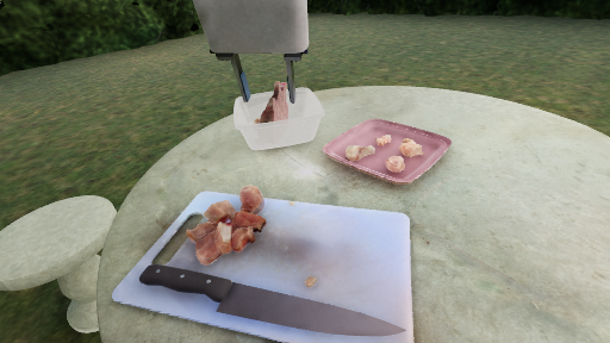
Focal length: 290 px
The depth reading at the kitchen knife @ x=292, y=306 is 0.282m.
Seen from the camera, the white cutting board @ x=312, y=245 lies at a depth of 0.349m.
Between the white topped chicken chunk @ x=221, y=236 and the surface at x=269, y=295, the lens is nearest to the surface at x=269, y=295.
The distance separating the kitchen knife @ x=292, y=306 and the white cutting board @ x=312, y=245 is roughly 0.081m.
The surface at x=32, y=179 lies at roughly 1.629m from the camera.
